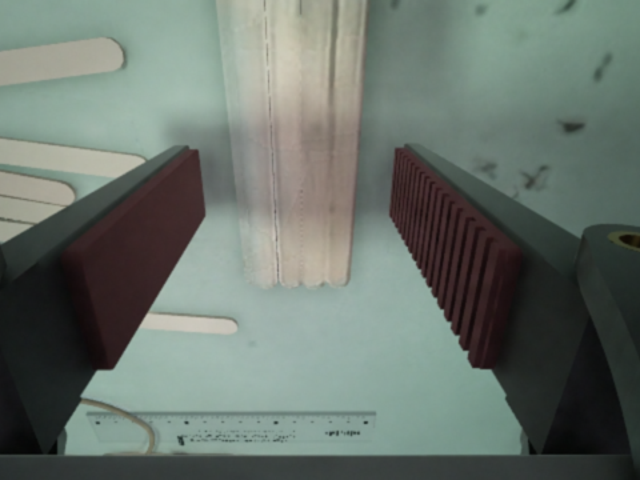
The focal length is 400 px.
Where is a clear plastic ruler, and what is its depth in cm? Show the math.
Pixel: (255, 432)
Edges: (148, 428), (374, 426)
Apparent size = √((374 - 148)² + (428 - 426)²) = 226 px
True size ≈ 12.8 cm
Depth = focal length × true size / apparent size = 400 × 12.8 / 226 = 22.7 cm
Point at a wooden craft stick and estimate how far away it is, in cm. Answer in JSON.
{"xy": [70, 162], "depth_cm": 14.3}
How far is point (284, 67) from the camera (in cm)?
12.3
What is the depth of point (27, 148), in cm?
14.0
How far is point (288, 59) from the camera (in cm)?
12.2
